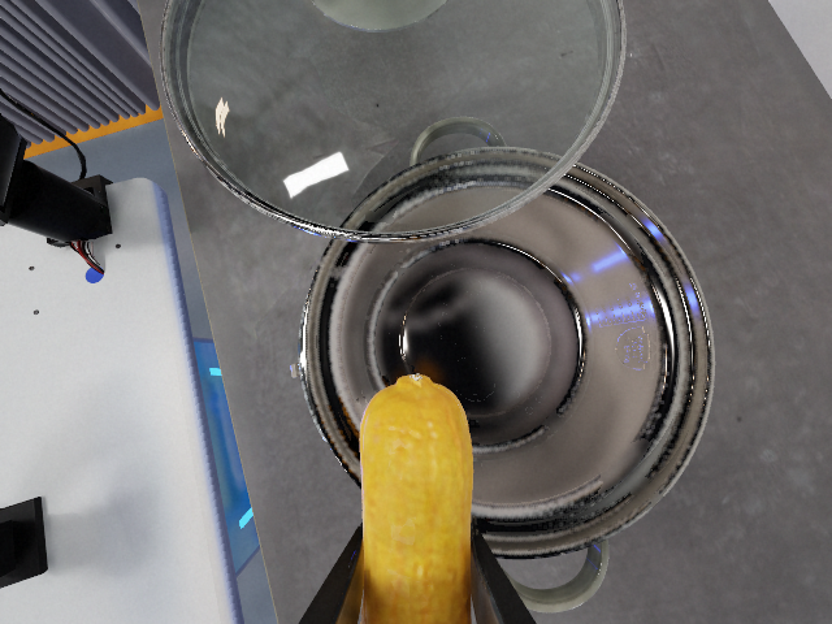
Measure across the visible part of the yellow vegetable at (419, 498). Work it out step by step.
Real size ~ 3.6 cm
Edges: (361, 498), (471, 498)
Apparent size = 471 - 361 = 110 px
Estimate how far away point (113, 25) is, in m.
0.96
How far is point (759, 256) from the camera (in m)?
0.31
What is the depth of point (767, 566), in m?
0.27
